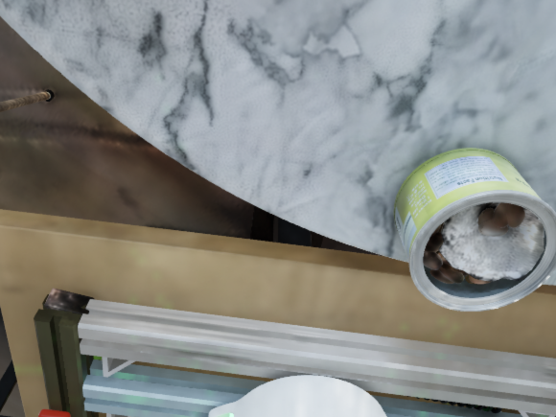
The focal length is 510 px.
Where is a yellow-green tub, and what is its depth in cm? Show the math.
Position in the image: (429, 199)
Opposite edges: (414, 170), (527, 295)
Apparent span = √((527 − 414)² + (295 − 170)²) = 169 px
Physical span ≈ 10.4 cm
Depth = focal length × physical span ÷ apparent span = 510 × 10.4 ÷ 169 = 31.4 cm
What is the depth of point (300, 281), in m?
0.439
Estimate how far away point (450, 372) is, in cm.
43.7
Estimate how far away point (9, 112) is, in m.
1.130
